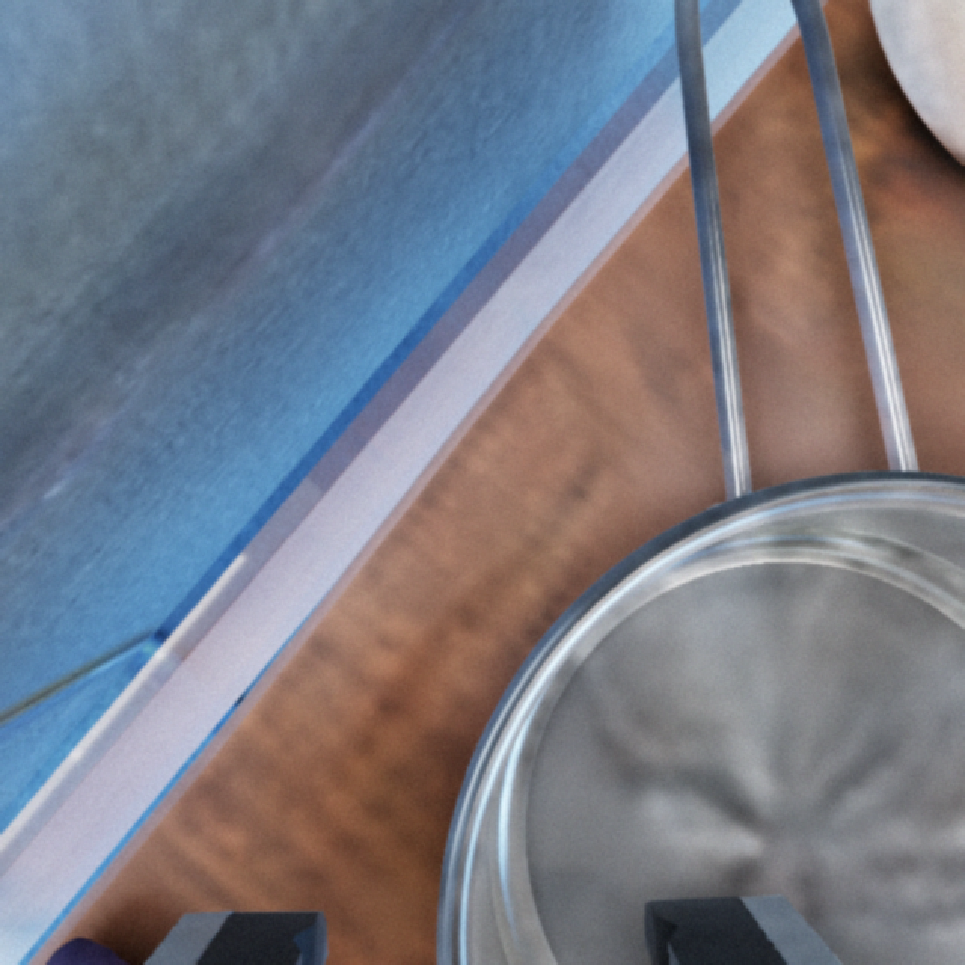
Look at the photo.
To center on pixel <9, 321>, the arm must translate left.
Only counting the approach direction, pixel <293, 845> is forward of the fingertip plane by 2.4 cm.
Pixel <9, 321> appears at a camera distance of 13.3 cm.
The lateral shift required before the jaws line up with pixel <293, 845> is 2.8 cm to the left.
